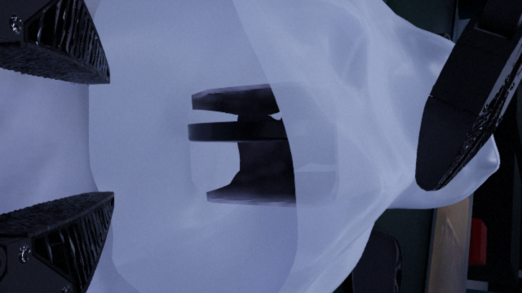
Q: Is pixel (256, 190) sitting left or right of the fingertips?
A: right
Q: How far must the end effector move forward until its tips are level with pixel (471, 31)?
A: around 8.2 cm
Q: fingertips to pixel (237, 129), full move in tool frame pls
A: 4.2 cm to the right, 0.4 cm up, 6.0 cm forward
Q: sideways move needed to align with pixel (471, 31)?
A: 15.8 cm to the right
